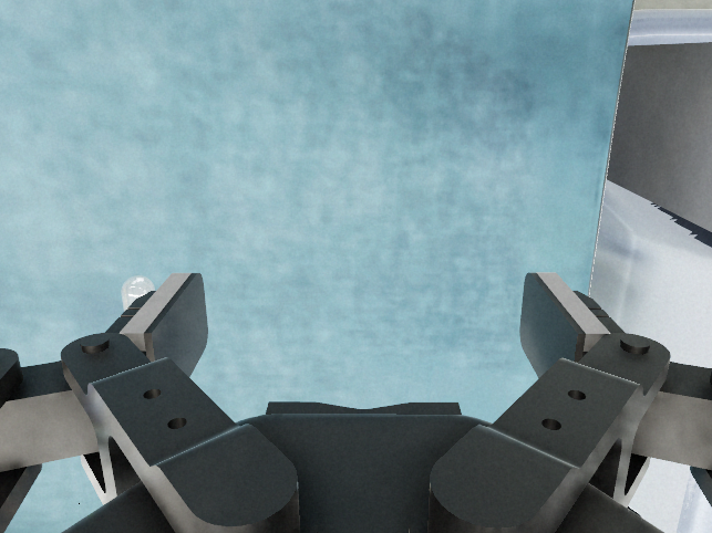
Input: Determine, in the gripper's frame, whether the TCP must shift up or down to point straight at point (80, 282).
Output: down
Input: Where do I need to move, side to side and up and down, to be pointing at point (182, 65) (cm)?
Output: left: 10.3, up: 5.9
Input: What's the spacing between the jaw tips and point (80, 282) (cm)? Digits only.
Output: 27.3
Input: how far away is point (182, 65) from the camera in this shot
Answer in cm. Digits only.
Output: 31.7
